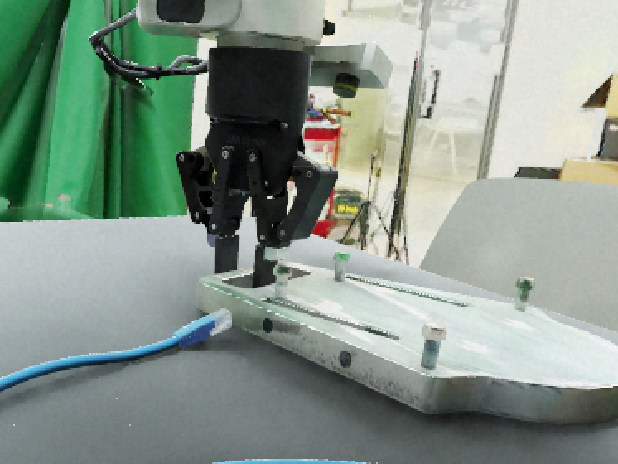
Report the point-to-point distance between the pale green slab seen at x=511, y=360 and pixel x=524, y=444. 59 mm or so.
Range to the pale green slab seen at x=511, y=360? About 367 mm.
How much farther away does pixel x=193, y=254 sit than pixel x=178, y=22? Roughly 210 mm.
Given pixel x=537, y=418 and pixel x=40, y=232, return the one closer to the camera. Pixel x=537, y=418 is closer to the camera.
